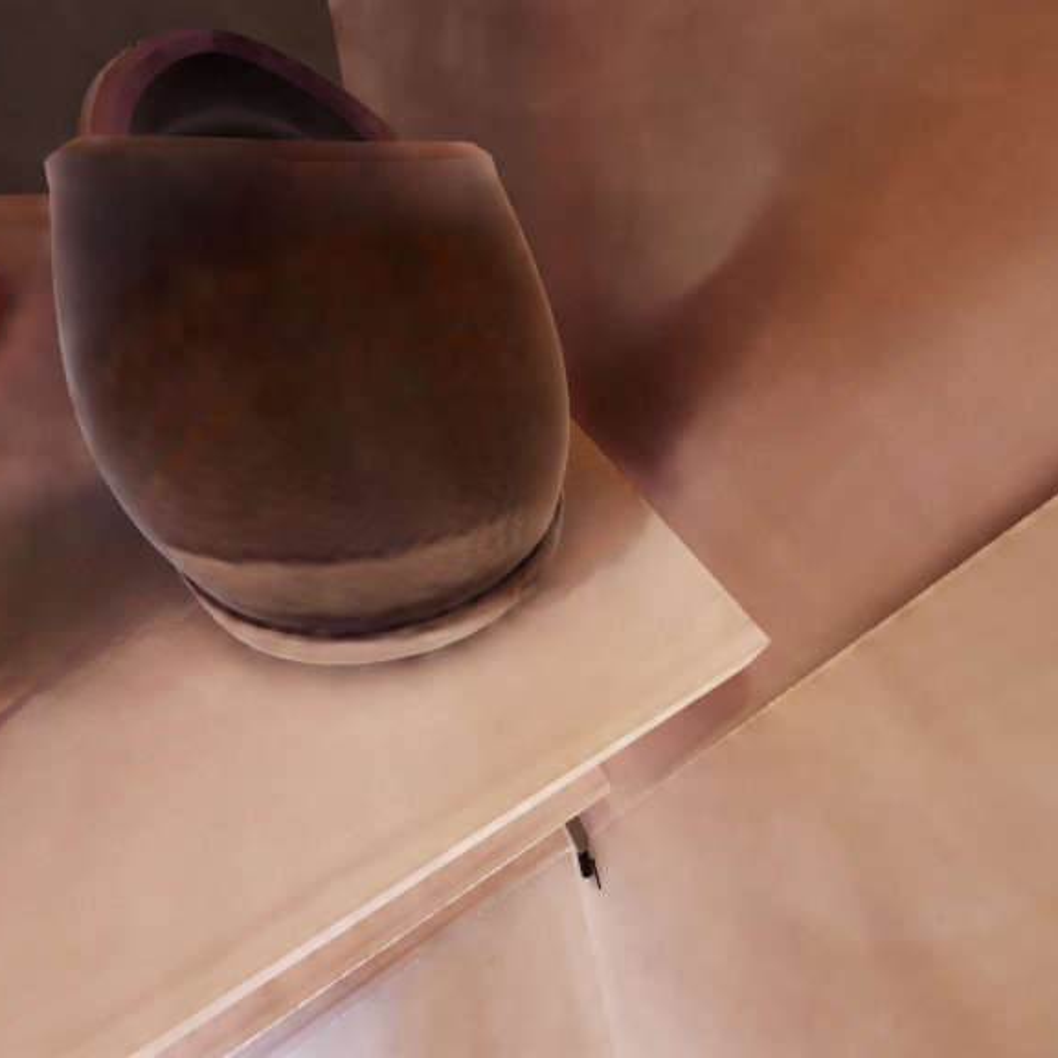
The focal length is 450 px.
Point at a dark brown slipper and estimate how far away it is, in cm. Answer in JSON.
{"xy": [258, 392], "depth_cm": 4.6}
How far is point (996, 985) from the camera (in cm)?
6.6
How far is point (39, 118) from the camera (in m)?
0.200
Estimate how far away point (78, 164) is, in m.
0.039
